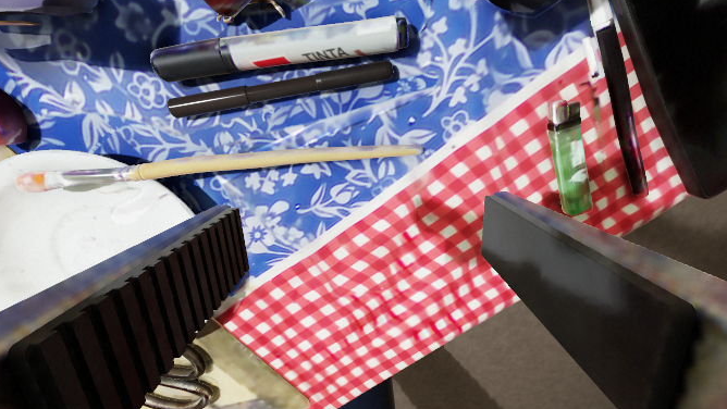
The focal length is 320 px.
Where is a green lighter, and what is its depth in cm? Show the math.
Pixel: (559, 124)
Edge pixels: (561, 100), (576, 216)
Size in the image = √((576 − 561)² + (216 − 100)²) = 117 px
Actual size ≈ 8.2 cm
Depth = focal length × actual size ÷ size in the image = 320 × 8.2 ÷ 117 = 22.4 cm
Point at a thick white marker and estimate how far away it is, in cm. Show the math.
Pixel: (306, 40)
Edge pixels: (152, 65), (407, 30)
Size in the image = √((407 − 152)² + (65 − 30)²) = 257 px
Actual size ≈ 14.3 cm
Depth = focal length × actual size ÷ size in the image = 320 × 14.3 ÷ 257 = 17.8 cm
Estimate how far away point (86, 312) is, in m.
0.043
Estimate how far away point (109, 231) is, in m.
0.217
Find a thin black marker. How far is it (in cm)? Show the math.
Pixel: (271, 93)
Edge pixels: (247, 95), (392, 68)
Size in the image = √((392 − 247)² + (95 − 68)²) = 147 px
Actual size ≈ 8.9 cm
Depth = focal length × actual size ÷ size in the image = 320 × 8.9 ÷ 147 = 19.4 cm
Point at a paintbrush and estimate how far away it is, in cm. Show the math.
Pixel: (41, 180)
Edge pixels: (15, 183), (420, 145)
Size in the image = √((420 − 15)² + (183 − 145)²) = 407 px
Actual size ≈ 23.8 cm
Depth = focal length × actual size ÷ size in the image = 320 × 23.8 ÷ 407 = 18.7 cm
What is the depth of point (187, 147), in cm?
20.9
